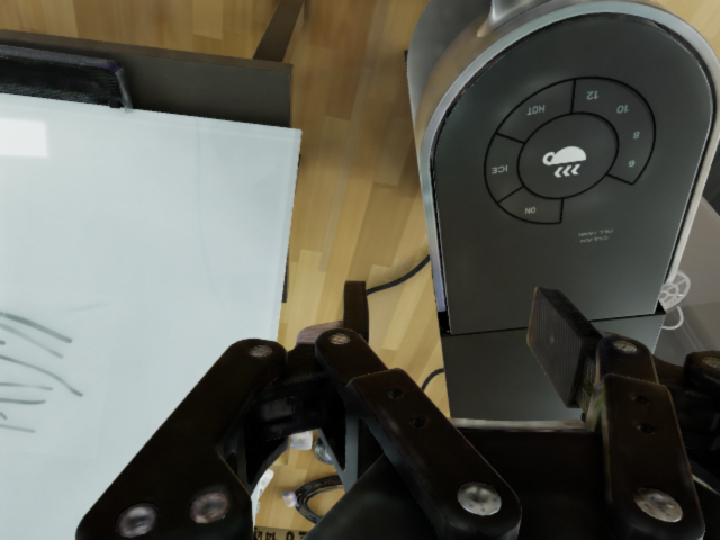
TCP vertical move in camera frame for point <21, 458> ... down
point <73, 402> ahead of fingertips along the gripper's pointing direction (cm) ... 8
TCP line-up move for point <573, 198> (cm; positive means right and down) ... (6, -2)
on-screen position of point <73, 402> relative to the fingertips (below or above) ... below
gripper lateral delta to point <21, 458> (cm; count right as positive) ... -21
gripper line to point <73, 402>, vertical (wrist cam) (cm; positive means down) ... 10
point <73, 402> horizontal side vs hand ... left
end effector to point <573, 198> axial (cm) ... 6
